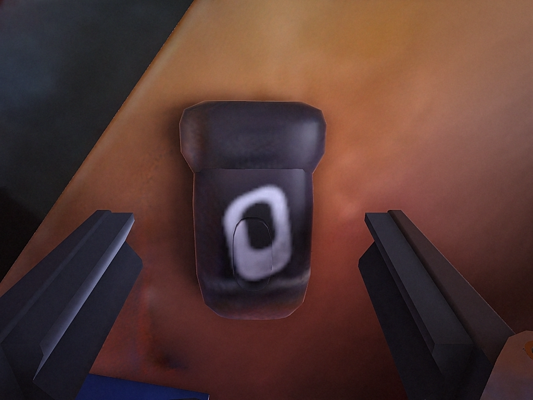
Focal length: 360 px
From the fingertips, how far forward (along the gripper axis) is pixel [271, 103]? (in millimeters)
~10 millimeters.
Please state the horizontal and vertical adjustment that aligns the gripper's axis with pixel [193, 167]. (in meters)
Left: 0.021 meters and up: 0.018 meters.
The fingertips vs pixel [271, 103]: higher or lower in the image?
Lower.
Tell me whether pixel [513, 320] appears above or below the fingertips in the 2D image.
Below.
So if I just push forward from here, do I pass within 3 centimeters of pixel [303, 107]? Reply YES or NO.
NO.
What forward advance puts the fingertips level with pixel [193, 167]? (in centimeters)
~0.7 centimeters.
